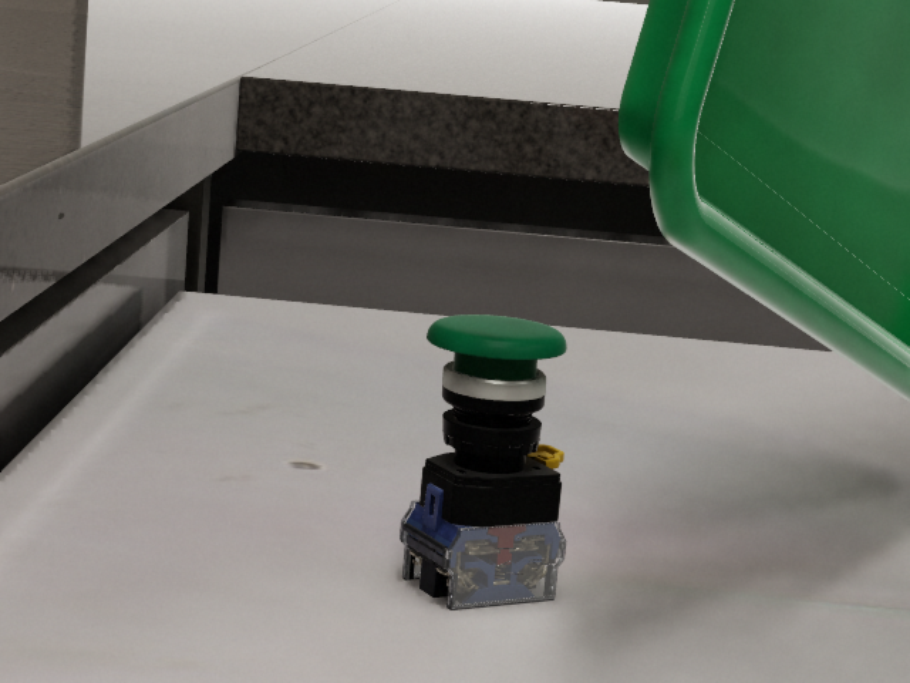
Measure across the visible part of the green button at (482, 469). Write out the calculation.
True size ≈ 7.8 cm
Edges: (482, 607), (484, 314)
Apparent size = √((484 − 482)² + (607 − 314)²) = 293 px
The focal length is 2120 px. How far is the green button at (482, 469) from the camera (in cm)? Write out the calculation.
Distance from the camera = focal length × true size ÷ apparent size = 2120 × 7.8 ÷ 293 = 56.4 cm
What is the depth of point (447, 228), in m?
1.06
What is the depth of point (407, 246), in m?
1.06
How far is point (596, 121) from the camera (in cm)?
102.4
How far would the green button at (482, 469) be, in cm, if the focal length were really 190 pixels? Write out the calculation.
Distance from the camera = focal length × true size ÷ apparent size = 190 × 7.8 ÷ 293 = 5.1 cm
